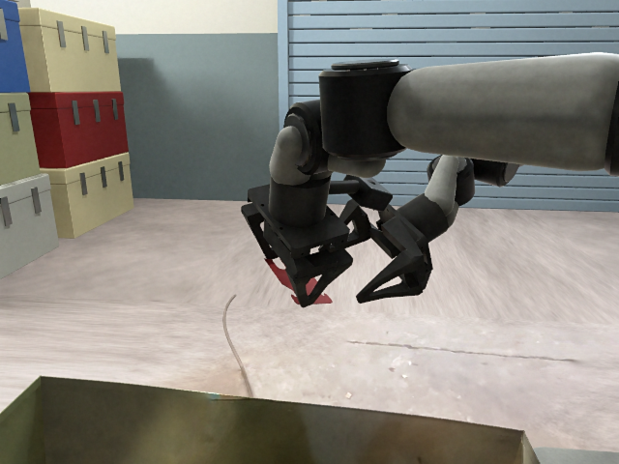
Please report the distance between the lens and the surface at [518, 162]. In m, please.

0.27 m

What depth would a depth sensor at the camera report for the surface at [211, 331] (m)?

1.51 m

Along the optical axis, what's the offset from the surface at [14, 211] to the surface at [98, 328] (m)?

-0.46 m

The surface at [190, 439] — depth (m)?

0.63 m

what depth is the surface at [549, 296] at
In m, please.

1.78 m

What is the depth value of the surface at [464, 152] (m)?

0.28 m

